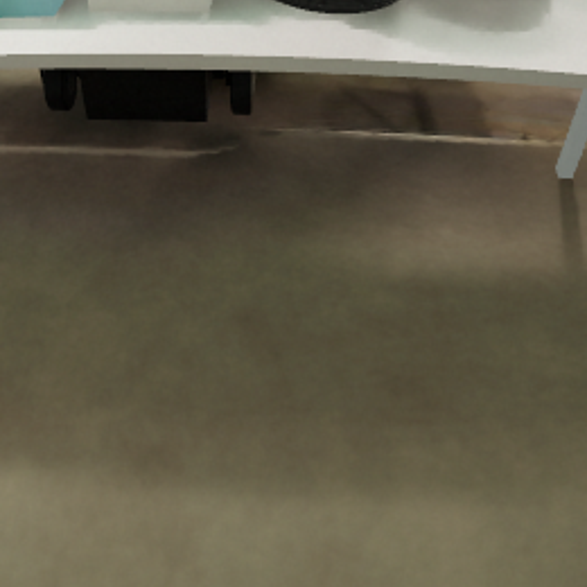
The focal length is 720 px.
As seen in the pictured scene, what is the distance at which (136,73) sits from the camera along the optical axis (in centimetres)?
172.4

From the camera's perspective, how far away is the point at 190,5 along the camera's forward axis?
3.141 feet

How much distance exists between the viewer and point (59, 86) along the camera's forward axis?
177.7 cm

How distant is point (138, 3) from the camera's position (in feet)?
3.126

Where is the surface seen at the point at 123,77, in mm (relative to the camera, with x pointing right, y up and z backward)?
(-432, 549, -1734)

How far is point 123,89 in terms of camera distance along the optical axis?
69.41 inches

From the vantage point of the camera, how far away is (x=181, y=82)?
1749 millimetres

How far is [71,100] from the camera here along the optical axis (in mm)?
1876

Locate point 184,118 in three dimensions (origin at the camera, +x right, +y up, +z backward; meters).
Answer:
(-0.288, 0.463, -1.843)

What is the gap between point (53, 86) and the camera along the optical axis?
69.87 inches

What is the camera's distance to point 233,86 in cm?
178.8

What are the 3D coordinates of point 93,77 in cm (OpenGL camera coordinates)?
(-51.0, 55.2, -173.2)
